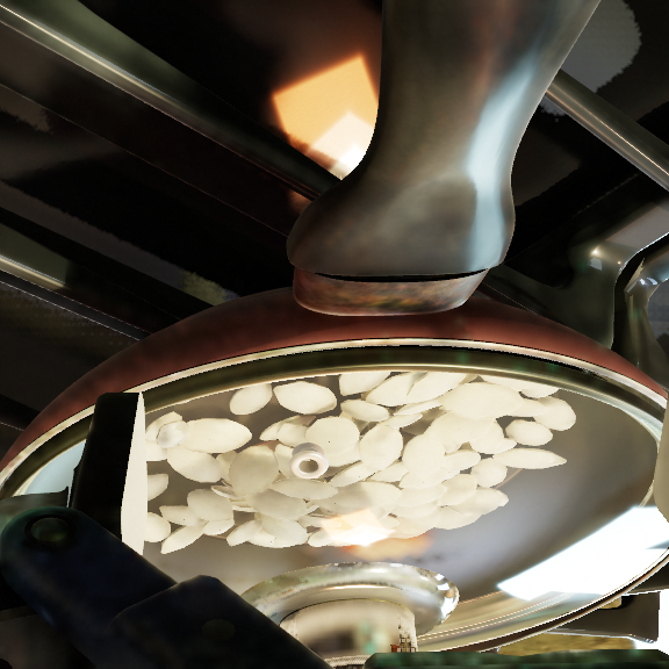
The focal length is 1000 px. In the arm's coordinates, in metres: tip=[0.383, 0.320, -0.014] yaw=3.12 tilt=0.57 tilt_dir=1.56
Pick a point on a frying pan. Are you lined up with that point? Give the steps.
Frying pan: pixel (374, 279)
Spot straight below the gripper: (368, 267)
Error right in the image ≈ 0.002 m
Error up in the image ≈ -0.004 m
Image right, in the arm's axes = (cos(yaw), sin(yaw)) = (cos(3.12), sin(3.12)) = (-1.000, 0.022)
Image up, in the arm's axes = (-sin(yaw), cos(yaw)) = (-0.022, -1.000)
Move = error right · image right + error up · image up = 0.002 · (-1.000, 0.022) + (-0.004) · (-0.022, -1.000) = (-0.002, 0.004) m
Target = tip + move = (0.383, 0.320) + (-0.002, 0.004) = (0.381, 0.324) m
Distance to move = √((-0.002)² + 0.004²) = 0.004 m
Lined up (within 0.02 m)? 0.004 < 0.02, so yes
